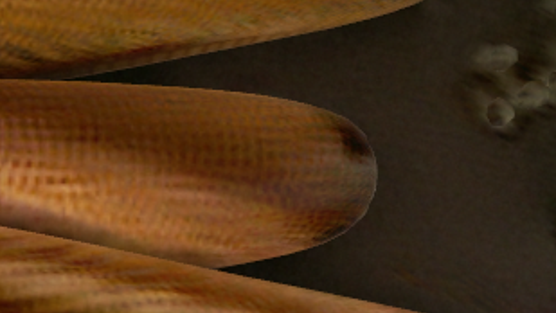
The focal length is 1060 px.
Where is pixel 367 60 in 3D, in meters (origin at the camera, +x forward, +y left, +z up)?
(0.269, -0.022, 0.024)

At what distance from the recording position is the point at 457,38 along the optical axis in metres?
0.275

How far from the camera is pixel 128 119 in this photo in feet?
0.681

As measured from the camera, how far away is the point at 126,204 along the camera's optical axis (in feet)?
0.666

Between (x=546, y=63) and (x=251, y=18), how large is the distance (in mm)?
80

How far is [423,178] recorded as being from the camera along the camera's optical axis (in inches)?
9.92

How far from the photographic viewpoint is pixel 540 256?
24.3 cm

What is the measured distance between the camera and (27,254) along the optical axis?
17.3 centimetres

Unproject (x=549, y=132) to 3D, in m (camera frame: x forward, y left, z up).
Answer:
(0.262, -0.066, 0.006)

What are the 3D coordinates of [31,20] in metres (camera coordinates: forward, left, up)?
(0.223, 0.052, 0.029)

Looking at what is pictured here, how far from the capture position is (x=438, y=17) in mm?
278

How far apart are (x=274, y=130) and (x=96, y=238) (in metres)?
0.042

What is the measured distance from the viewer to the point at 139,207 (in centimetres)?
20.4

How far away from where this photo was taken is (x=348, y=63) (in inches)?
10.57

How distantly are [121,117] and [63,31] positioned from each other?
0.103 ft
